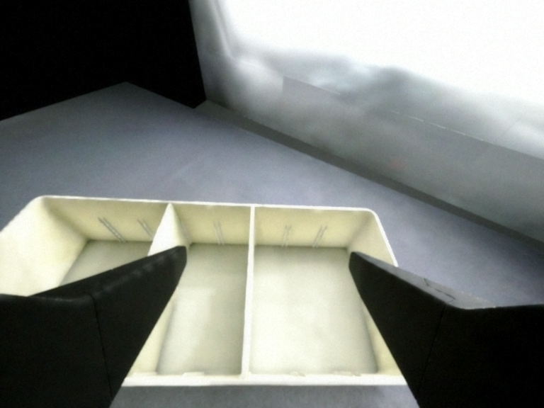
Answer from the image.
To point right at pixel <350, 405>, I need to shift 0.060 metres right and 0.127 metres down.
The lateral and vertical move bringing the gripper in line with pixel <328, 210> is 0.054 metres right and 0.005 metres up.
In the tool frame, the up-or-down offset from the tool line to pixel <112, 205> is 0.011 metres up.
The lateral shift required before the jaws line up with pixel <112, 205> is 0.133 metres left.
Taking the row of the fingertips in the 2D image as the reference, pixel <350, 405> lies below it.
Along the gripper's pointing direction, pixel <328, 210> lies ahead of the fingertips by 0.074 metres.
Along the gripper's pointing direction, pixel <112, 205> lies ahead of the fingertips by 0.075 metres.
